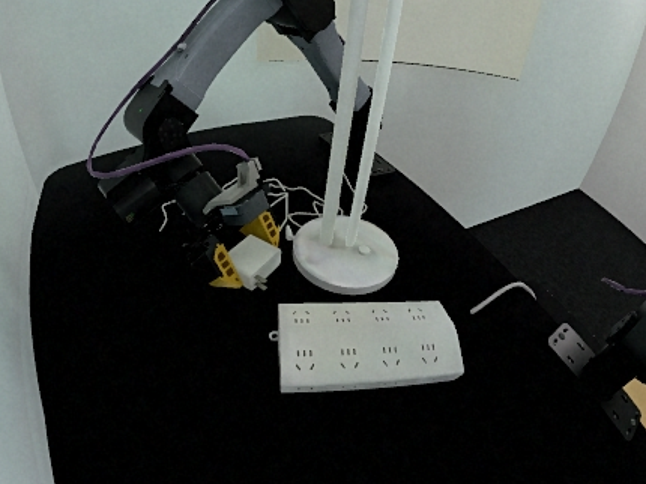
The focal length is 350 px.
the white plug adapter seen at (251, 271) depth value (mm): 420
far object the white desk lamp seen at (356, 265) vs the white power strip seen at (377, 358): white desk lamp
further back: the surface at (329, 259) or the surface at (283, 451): surface at (329, 259)
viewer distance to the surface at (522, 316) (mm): 454
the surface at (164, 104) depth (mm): 333
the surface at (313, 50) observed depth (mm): 465
